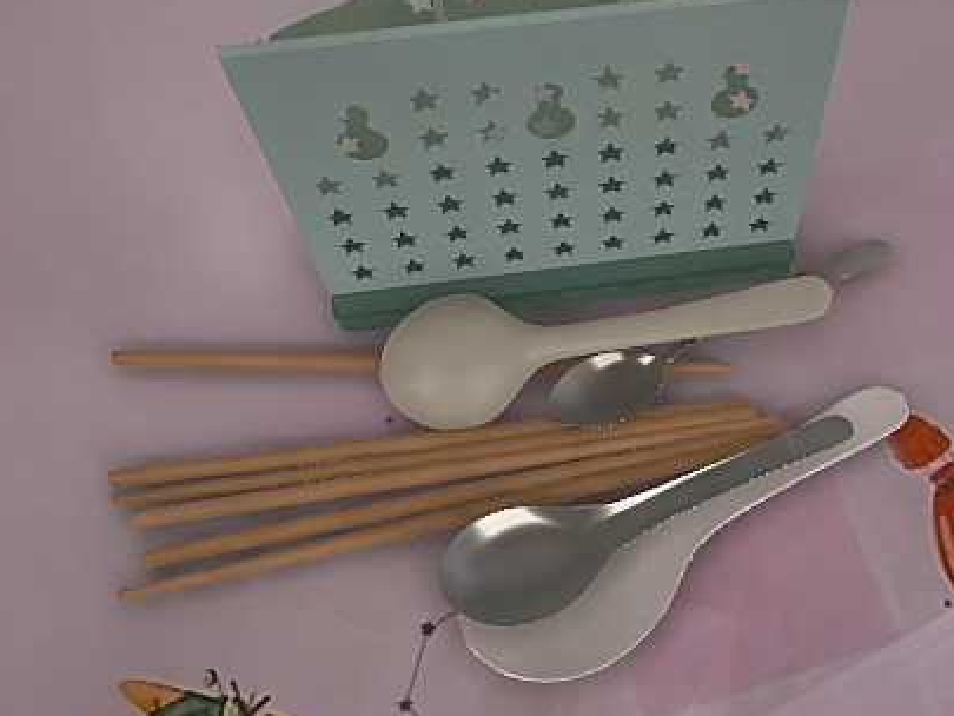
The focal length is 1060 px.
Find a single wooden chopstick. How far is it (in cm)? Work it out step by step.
Pixel: (236, 363)
Opposite edges: (111, 357), (381, 362)
Size in pixels = sqrt((381 - 111)^2 + (362 - 357)^2) = 270 px
True size ≈ 10.7 cm
Depth = focal length * true size / size in pixels = 1060 * 10.7 / 270 = 42.0 cm
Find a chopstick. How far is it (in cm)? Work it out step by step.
Pixel: (472, 514)
Opposite edges: (115, 596), (753, 446)
Size in pixels = sqrt((753 - 115)^2 + (596 - 446)^2) = 655 px
True size ≈ 23.9 cm
Depth = focal length * true size / size in pixels = 1060 * 23.9 / 655 = 38.7 cm
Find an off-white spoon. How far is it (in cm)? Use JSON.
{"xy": [460, 354], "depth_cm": 39.6}
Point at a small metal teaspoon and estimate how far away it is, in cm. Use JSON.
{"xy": [608, 396], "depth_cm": 41.4}
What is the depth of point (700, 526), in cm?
38.8
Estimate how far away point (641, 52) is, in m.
0.322
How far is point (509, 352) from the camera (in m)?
0.401
